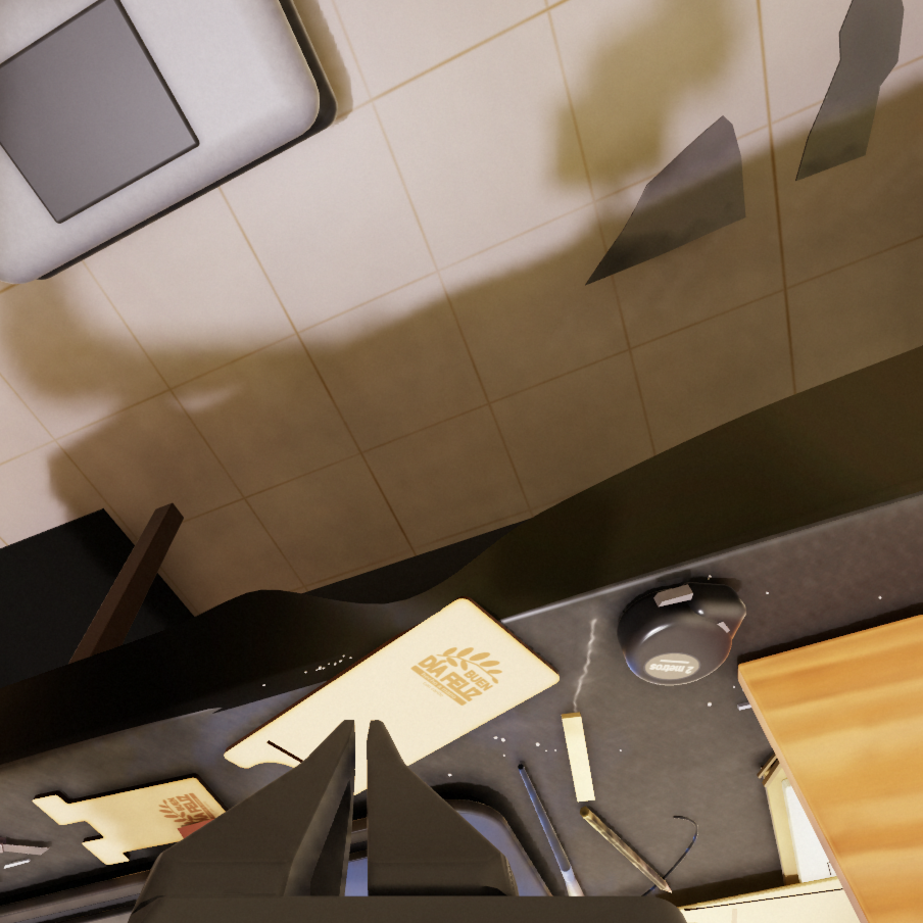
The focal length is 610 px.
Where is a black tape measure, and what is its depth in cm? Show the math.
Location: (685, 644)
Edge pixels: (622, 653), (746, 612)
Span in pixels = sqrt((746 - 622)^2 + (653 - 612)^2) = 131 px
True span: about 5.9 cm
Distance from the camera = focal length * true span / span in pixels = 610 * 5.9 / 131 = 27.5 cm
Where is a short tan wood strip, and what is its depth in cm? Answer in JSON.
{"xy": [583, 772], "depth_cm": 37.6}
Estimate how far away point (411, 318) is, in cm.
98.3
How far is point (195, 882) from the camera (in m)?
0.079
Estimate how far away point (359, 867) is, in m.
0.389
